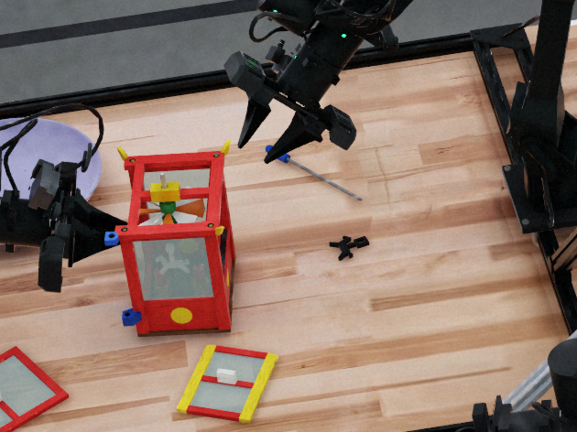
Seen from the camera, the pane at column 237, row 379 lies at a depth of 2.49 m.
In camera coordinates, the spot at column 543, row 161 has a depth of 2.56 m.
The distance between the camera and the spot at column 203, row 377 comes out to 2.49 m.
